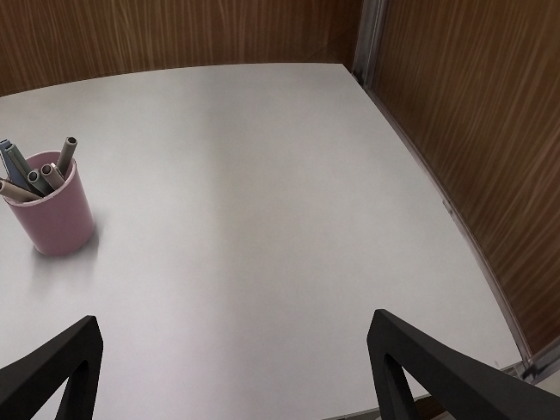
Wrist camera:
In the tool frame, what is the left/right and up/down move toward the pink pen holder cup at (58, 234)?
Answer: Left: 7.6 inches, then down: 4.2 inches
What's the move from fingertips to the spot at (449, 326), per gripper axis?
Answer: Right: 9.3 inches, then down: 6.9 inches, then forward: 6.5 inches
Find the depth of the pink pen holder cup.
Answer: 15.2 inches
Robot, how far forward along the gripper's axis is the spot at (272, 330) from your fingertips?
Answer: 7.0 inches
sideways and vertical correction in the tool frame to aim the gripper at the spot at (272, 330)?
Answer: Right: 1.6 inches, then down: 6.8 inches
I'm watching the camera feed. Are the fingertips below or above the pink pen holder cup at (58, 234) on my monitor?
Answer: Below
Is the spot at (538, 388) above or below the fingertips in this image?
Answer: Below
